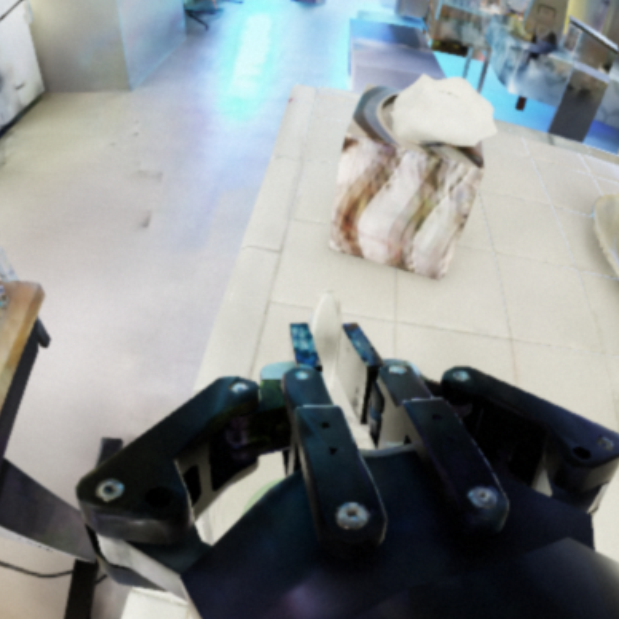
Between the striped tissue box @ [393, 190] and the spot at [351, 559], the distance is 33.0 centimeters.
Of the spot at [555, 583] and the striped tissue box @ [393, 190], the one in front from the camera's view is the spot at [555, 583].
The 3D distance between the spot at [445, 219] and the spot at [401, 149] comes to 7.6 centimeters.
